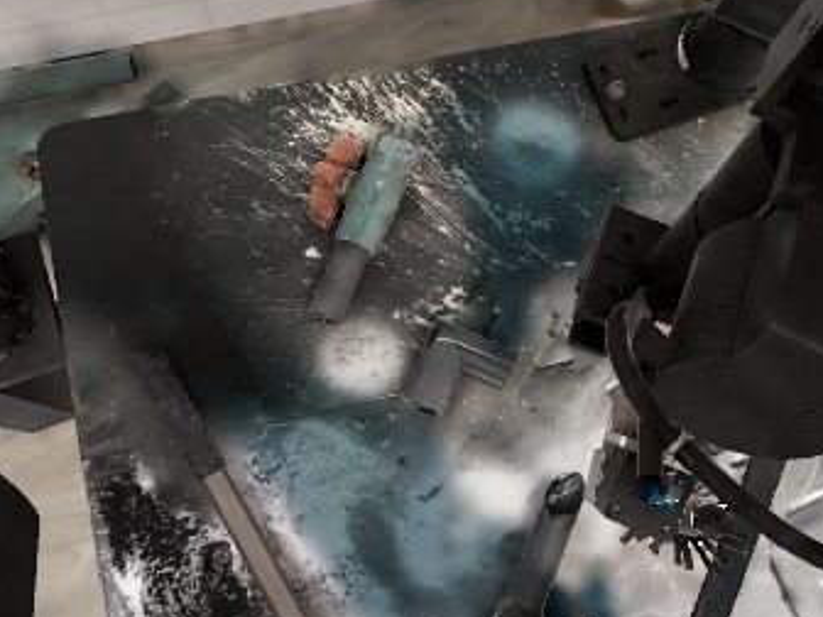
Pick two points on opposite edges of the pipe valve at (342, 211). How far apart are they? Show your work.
Physical size ≈ 5.6 cm
Edge pixels: (311, 196), (384, 232)
Size in the image = √((384 − 311)² + (232 − 196)²) = 81 px
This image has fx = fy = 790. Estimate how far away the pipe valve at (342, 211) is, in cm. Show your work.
Depth = focal length × physical size / size in the image = 790 × 5.6 / 81 = 54.6 cm
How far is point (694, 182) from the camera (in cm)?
55.9
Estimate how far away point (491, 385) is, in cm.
50.7
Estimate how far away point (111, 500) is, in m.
0.501
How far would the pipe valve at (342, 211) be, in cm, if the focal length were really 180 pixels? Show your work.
Depth = focal length × physical size / size in the image = 180 × 5.6 / 81 = 12.4 cm
